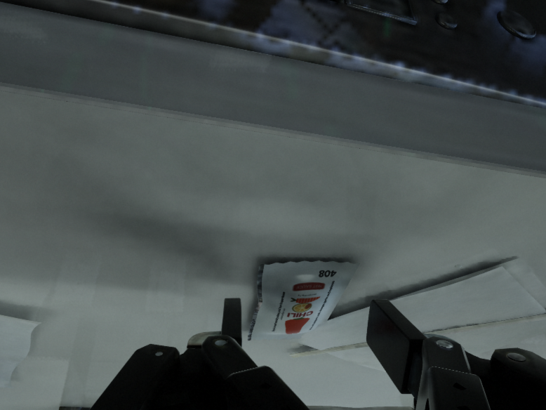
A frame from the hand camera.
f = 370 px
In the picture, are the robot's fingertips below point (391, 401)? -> Nope.
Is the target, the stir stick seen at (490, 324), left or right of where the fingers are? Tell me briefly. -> Right.
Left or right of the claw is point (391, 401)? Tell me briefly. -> Right for point (391, 401).
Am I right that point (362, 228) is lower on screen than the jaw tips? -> Nope.
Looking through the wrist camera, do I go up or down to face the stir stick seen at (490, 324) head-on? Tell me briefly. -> That's a move down.
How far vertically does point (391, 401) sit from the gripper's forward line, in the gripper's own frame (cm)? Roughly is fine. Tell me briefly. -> 20 cm down in the wrist view.
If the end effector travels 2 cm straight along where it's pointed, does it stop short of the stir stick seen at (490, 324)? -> yep
